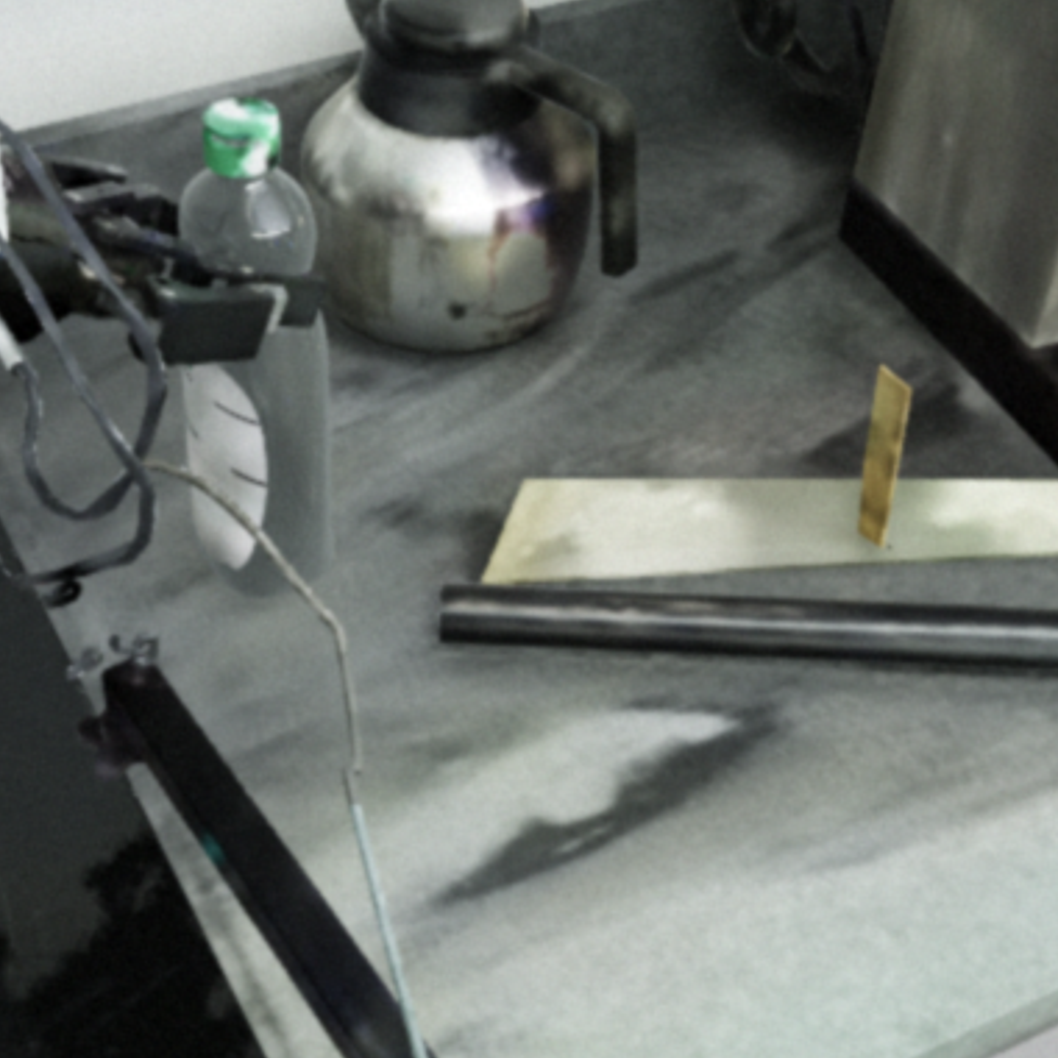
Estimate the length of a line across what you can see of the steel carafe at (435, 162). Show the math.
Physical size ≈ 19.2 cm
Edge pixels: (301, 162), (636, 162)
Apparent size = 636 − 301 = 335 px
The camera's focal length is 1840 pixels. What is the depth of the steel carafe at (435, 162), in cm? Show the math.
Depth = focal length × physical size ÷ apparent size = 1840 × 19.2 ÷ 335 = 105.5 cm
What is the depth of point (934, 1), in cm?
100.5
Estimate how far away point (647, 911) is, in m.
0.780
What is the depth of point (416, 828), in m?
0.813
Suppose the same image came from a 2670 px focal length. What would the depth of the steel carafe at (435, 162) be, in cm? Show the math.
Depth = focal length × physical size ÷ apparent size = 2670 × 19.2 ÷ 335 = 153.0 cm
